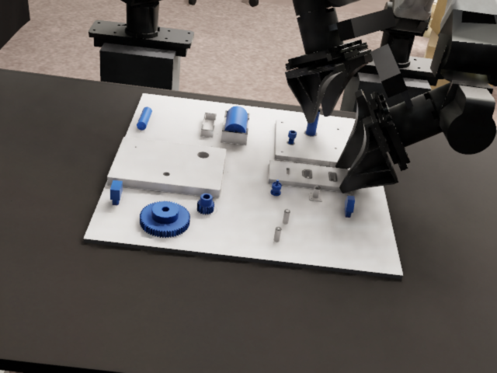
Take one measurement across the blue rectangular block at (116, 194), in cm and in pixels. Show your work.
True size ≈ 3.3 cm
Edges: (116, 180), (116, 205)
Size in the image = 205 − 180 = 25 px
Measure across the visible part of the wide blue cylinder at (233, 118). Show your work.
True size ≈ 3.3 cm
Edges: (226, 117), (247, 120)
Size in the image = √((247 − 226)² + (120 − 117)²) = 21 px
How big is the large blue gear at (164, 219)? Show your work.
True size ≈ 6.2 cm
Edges: (139, 219), (190, 219)
Size in the image = 190 − 139 = 51 px
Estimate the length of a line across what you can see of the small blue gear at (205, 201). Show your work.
True size ≈ 2.8 cm
Edges: (205, 193), (205, 215)
Size in the image = 215 − 193 = 22 px
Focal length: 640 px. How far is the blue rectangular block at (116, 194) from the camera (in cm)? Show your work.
Depth = focal length × true size ÷ size in the image = 640 × 3.3 ÷ 25 = 84.5 cm
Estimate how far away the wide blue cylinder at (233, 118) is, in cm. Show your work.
Depth = focal length × true size ÷ size in the image = 640 × 3.3 ÷ 21 = 100.6 cm
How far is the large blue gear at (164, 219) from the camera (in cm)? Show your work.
Depth = focal length × true size ÷ size in the image = 640 × 6.2 ÷ 51 = 77.8 cm
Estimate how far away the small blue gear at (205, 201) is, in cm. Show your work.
Depth = focal length × true size ÷ size in the image = 640 × 2.8 ÷ 22 = 81.5 cm
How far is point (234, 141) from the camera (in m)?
0.96
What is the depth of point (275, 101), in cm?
279.8
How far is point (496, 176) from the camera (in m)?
0.99
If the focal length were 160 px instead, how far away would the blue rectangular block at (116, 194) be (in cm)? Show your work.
Depth = focal length × true size ÷ size in the image = 160 × 3.3 ÷ 25 = 21.1 cm
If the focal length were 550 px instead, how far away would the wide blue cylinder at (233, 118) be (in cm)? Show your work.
Depth = focal length × true size ÷ size in the image = 550 × 3.3 ÷ 21 = 86.4 cm
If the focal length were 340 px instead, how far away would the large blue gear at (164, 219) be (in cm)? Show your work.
Depth = focal length × true size ÷ size in the image = 340 × 6.2 ÷ 51 = 41.3 cm
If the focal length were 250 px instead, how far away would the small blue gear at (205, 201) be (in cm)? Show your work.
Depth = focal length × true size ÷ size in the image = 250 × 2.8 ÷ 22 = 31.8 cm
